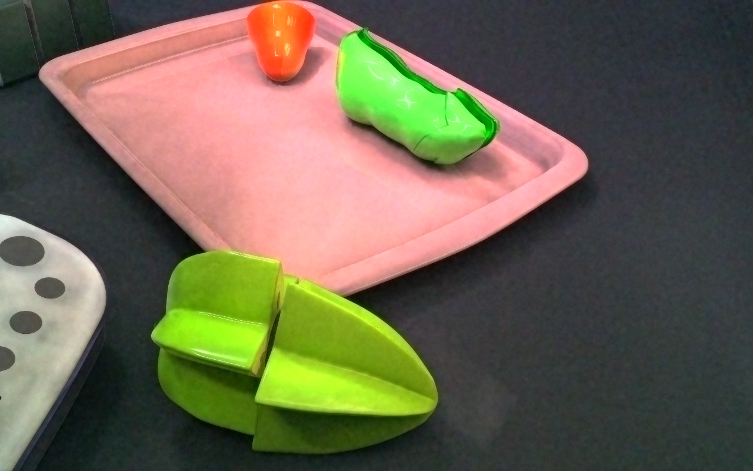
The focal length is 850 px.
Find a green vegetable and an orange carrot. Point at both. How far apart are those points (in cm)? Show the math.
Green vegetable: pixel (392, 114), depth ≈ 34.2 cm
Orange carrot: pixel (282, 40), depth ≈ 39.3 cm
Offset across the image ≈ 6.4 cm
Depth offset = 39.3 - 34.2 = 5.1 cm
Total distance = √(offset across the image² + depth offset²) = √(6.4² + 5.1²) = 8.2 cm
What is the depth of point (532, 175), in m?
0.341
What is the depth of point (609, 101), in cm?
39.6
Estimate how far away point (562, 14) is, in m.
0.477
